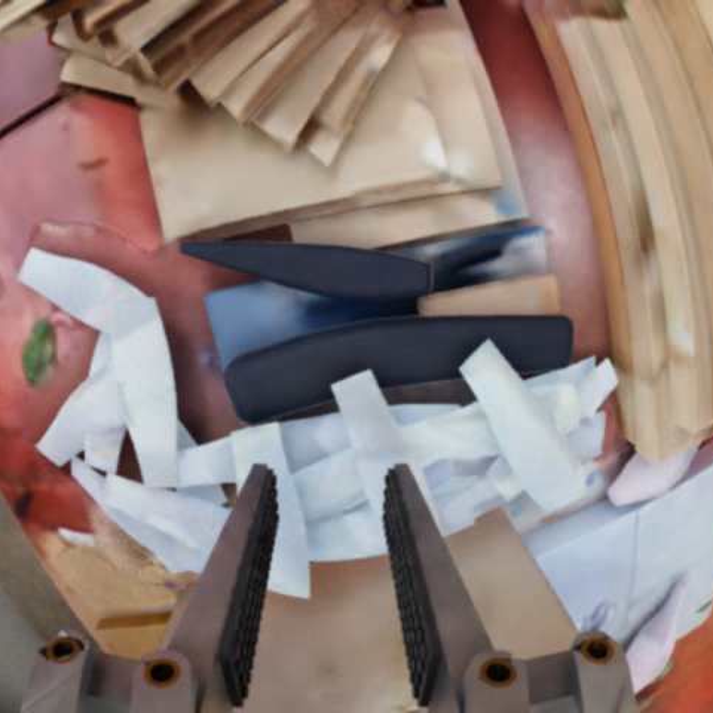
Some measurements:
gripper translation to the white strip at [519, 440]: 6.9 cm right, 1.0 cm up, 1.8 cm forward
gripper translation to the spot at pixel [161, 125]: 6.8 cm left, 12.9 cm up, 5.0 cm forward
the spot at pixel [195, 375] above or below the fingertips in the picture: above
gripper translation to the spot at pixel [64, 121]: 12.5 cm left, 14.4 cm up, 6.3 cm forward
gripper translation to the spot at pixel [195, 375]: 6.0 cm left, 2.2 cm up, 6.2 cm forward
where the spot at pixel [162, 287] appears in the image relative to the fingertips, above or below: above
